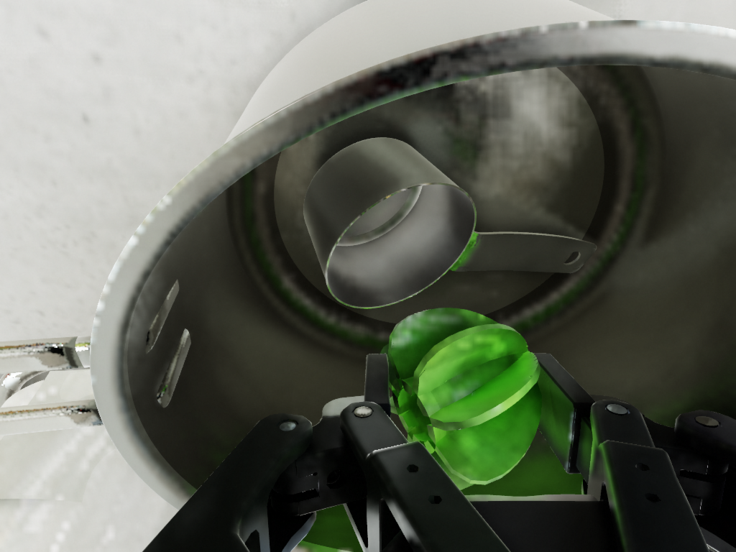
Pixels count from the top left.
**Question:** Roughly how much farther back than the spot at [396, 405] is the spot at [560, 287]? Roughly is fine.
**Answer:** 2 in

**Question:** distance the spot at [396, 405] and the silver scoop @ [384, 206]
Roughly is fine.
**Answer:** 3 in

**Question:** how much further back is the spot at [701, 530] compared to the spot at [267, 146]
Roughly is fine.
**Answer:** 2 in

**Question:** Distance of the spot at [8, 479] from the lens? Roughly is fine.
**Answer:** 7 in

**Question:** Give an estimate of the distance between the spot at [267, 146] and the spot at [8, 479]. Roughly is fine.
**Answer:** 8 in

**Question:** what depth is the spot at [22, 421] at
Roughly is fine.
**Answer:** 4 in

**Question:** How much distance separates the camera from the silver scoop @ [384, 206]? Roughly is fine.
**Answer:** 7 in

